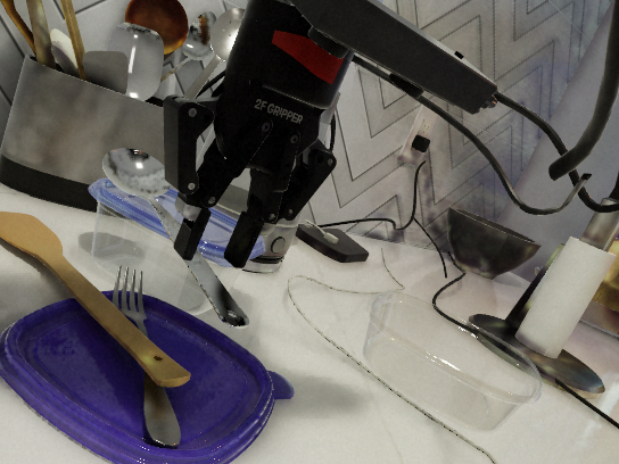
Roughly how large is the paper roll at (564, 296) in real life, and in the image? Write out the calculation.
Real size ≈ 15.8 cm
Edge pixels: (534, 350), (592, 246)
Apparent size = sqrt((592 - 534)^2 + (350 - 246)^2) = 119 px
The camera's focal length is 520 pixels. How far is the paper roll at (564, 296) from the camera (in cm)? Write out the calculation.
Distance = focal length * real size / apparent size = 520 * 15.8 / 119 = 69.0 cm
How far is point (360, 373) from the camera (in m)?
0.482
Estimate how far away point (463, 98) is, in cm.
30.0
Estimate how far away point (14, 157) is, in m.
0.577
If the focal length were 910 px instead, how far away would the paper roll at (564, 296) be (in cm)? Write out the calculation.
Distance = focal length * real size / apparent size = 910 * 15.8 / 119 = 120.8 cm
